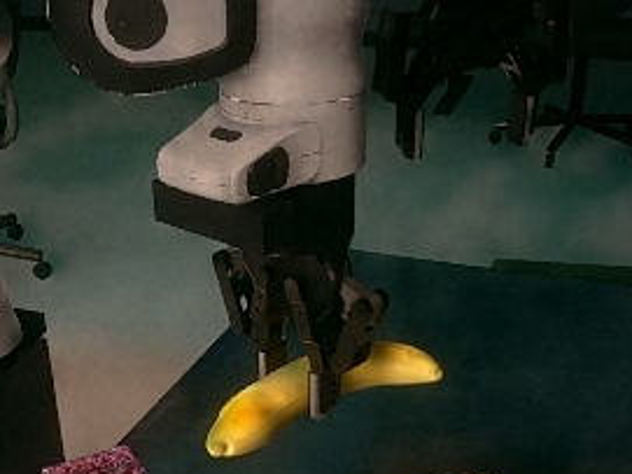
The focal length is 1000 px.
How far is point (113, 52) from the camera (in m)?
0.523
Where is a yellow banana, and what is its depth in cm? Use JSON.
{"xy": [250, 430], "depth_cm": 63.5}
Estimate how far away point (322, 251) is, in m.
0.608
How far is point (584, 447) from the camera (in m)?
0.970
